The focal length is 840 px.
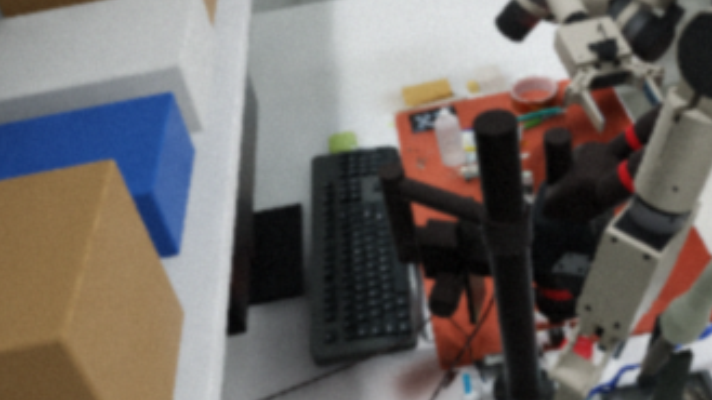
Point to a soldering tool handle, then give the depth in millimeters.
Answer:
(678, 325), 884 millimeters

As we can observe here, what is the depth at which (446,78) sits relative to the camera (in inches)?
64.95

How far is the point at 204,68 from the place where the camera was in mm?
628

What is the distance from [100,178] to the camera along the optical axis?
383mm

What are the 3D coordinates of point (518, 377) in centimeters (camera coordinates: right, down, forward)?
(19.8, 21.5, 102.6)

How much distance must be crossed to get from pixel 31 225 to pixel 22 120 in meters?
0.239

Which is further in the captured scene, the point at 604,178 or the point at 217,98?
the point at 604,178

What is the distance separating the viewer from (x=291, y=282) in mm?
1290

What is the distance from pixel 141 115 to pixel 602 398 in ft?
2.404

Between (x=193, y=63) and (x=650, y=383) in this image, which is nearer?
(x=193, y=63)

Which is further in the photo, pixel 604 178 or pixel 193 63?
pixel 604 178

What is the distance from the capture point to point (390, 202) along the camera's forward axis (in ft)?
3.205

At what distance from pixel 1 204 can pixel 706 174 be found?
40.6 centimetres

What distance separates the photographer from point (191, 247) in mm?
503

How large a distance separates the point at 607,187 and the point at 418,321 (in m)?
0.436

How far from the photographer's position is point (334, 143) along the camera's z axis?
1535 mm

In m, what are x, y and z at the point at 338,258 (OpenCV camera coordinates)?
(-0.025, 0.088, 1.295)

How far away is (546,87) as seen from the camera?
1.541m
